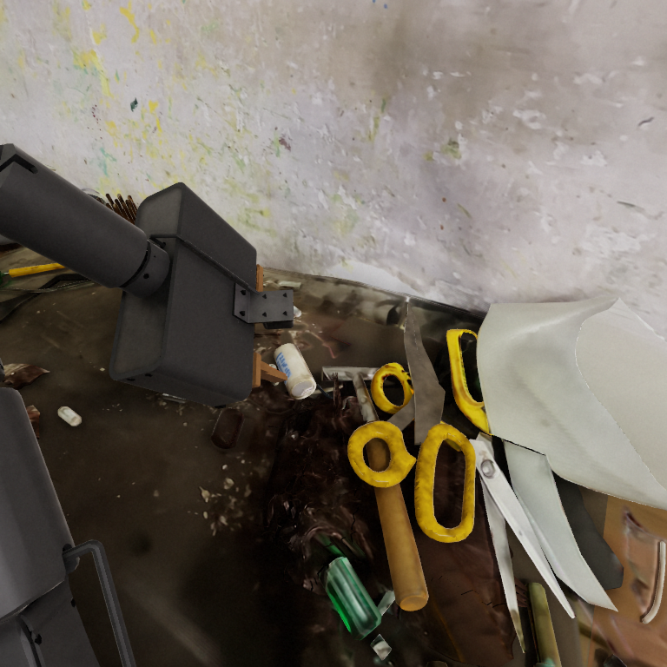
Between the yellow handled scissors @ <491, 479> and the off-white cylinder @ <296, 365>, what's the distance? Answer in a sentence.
I get 21.4 centimetres.
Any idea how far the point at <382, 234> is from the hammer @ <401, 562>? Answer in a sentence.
That's roughly 35.6 centimetres.
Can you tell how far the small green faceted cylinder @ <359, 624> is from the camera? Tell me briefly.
Looks like 29.2 centimetres.
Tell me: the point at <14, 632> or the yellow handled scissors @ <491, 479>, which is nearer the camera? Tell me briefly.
the point at <14, 632>
